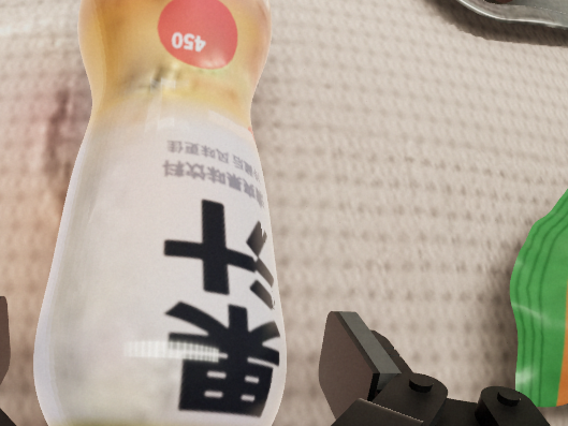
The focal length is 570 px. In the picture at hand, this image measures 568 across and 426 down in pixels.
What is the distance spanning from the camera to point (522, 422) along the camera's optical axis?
98 mm

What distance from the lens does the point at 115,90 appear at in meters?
0.15

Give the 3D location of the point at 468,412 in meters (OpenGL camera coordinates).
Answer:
(0.040, -0.040, -0.110)

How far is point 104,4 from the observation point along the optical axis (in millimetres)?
159

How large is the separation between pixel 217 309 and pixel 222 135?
0.05m

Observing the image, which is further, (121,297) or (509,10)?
(509,10)

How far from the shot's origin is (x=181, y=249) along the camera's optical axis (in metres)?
0.12

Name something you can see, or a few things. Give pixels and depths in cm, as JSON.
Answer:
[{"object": "drink bottle", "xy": [176, 261], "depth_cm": 11.9}]

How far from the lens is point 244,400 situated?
11.6 centimetres

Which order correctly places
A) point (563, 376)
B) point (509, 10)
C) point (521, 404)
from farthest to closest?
point (509, 10) > point (563, 376) > point (521, 404)

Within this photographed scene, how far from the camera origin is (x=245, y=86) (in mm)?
167

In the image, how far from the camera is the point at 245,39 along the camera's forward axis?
167 millimetres

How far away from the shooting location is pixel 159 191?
127 millimetres

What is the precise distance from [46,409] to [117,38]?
0.343 feet

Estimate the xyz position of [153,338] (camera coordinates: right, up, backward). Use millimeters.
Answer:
(-26, -25, -110)

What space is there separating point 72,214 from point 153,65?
0.05 meters

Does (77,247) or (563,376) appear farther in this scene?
(563,376)
